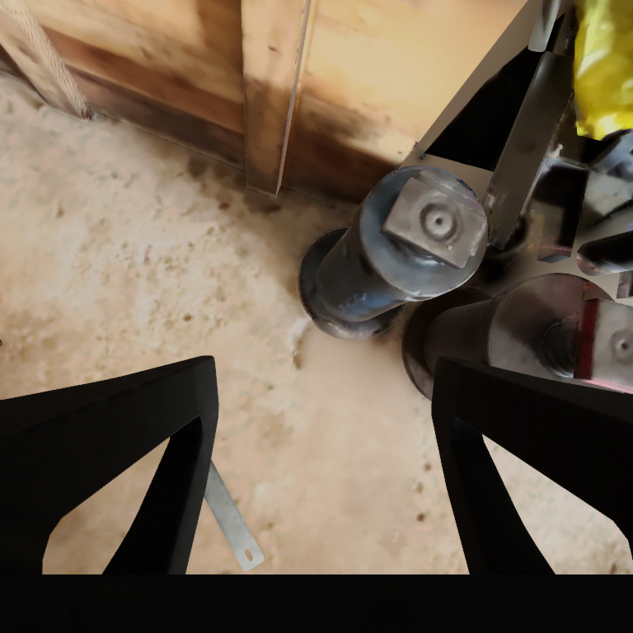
The estimated distance from the silver metal ruler at column 226, row 512 to the spot at pixel column 442, row 155 is 52.0 centimetres.
The range from the camera to the spot at pixel column 463, row 374 is 8.2 centimetres.
The distance from the camera to the silver metal ruler at column 226, row 512 comes out to 56.6 centimetres.
Out of the spot at pixel column 433, row 67 and the spot at pixel column 57, row 451, the one further from the camera is the spot at pixel column 433, row 67.
